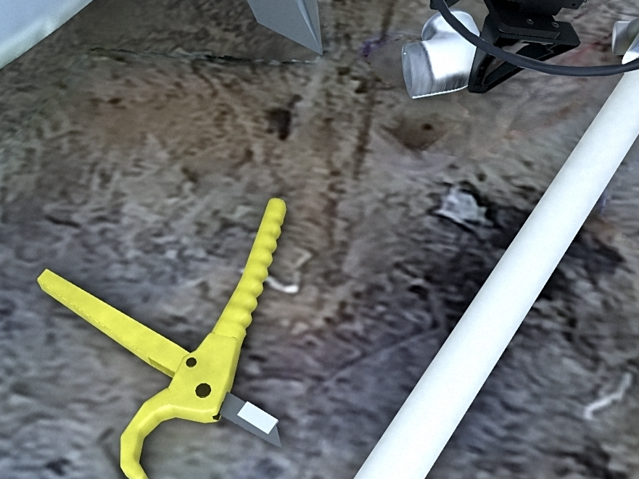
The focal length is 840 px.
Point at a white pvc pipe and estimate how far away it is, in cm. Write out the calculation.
Pixel: (455, 375)
Opposite edges: (483, 285), (526, 314)
Span in the image = sqrt((526 - 483)^2 + (314 - 285)^2) = 52 px
Physical span: about 2.9 cm
Distance from the camera = focal length * physical span / span in the image = 840 * 2.9 / 52 = 46.8 cm
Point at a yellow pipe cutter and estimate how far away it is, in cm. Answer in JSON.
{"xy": [191, 385], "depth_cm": 49.2}
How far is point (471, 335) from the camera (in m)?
0.465
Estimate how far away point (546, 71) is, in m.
0.469
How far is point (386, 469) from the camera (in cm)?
42.2
